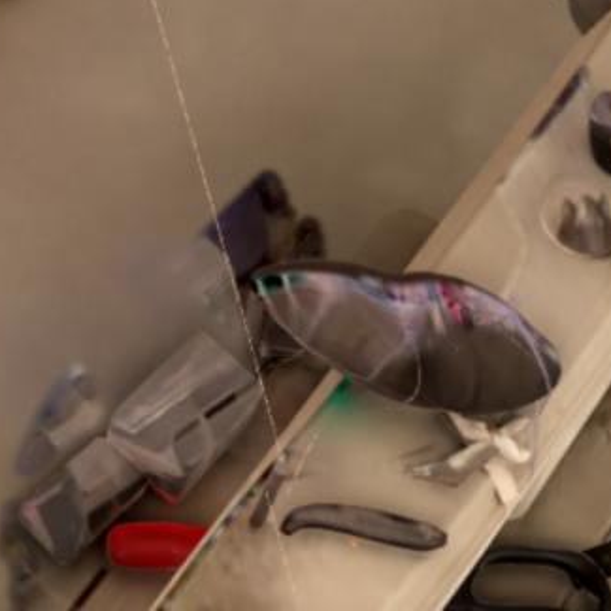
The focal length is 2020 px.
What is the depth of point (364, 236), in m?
1.029
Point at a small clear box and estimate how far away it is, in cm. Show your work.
Position in the image: (168, 402)
Edges: (50, 552), (239, 363)
Size in the image = √((239 − 50)² + (552 − 363)²) = 267 px
Actual size ≈ 12.5 cm
Distance = focal length × actual size ÷ size in the image = 2020 × 12.5 ÷ 267 = 94.6 cm
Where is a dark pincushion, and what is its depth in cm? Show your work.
Position in the image: (378, 319)
Edges: (288, 262), (535, 401)
Size in the image = √((535 − 288)² + (401 − 262)²) = 283 px
Actual size ≈ 9.9 cm
Distance = focal length × actual size ÷ size in the image = 2020 × 9.9 ÷ 283 = 70.7 cm
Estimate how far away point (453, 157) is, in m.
1.060
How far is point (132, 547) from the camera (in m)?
0.908
